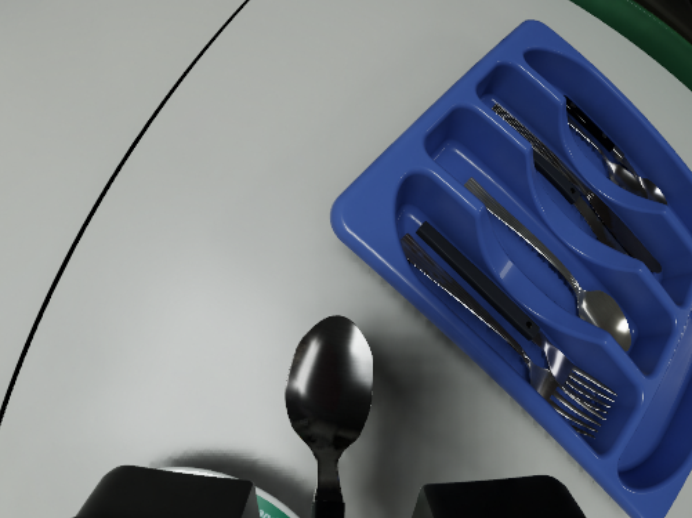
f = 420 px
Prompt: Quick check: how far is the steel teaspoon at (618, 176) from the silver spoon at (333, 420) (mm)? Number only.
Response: 336

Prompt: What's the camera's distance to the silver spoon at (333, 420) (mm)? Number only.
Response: 168

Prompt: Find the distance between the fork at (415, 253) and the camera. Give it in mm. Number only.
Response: 284

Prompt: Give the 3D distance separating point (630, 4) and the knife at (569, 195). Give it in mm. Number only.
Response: 345

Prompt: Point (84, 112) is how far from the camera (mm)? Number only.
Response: 294

